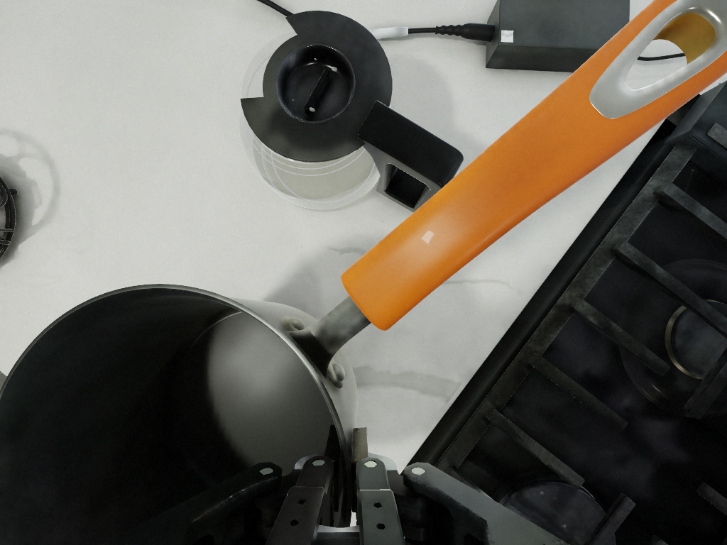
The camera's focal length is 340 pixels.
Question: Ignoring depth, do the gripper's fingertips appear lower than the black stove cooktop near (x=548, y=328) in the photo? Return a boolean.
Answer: True.

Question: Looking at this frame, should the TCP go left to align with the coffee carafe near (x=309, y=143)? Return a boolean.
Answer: true

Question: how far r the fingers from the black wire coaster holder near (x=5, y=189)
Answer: My estimate: 37.6 centimeters.

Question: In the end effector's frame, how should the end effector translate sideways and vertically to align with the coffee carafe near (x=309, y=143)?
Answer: Shift 2.6 centimeters to the left and 17.1 centimeters up.

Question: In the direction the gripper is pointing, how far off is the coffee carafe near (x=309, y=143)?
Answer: Estimated 2.5 centimeters.

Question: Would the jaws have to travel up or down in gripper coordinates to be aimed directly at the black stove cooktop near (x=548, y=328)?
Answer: It's up.

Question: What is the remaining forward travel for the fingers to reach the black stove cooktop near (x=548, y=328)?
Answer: Something like 10.8 centimeters.

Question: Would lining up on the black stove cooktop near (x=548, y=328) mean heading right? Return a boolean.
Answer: true

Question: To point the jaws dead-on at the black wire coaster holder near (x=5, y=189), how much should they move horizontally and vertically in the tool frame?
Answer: The in-plane displacement from the gripper axis to the black wire coaster holder near (x=5, y=189) amounts to 31.3 centimeters to the left and 16.9 centimeters up.

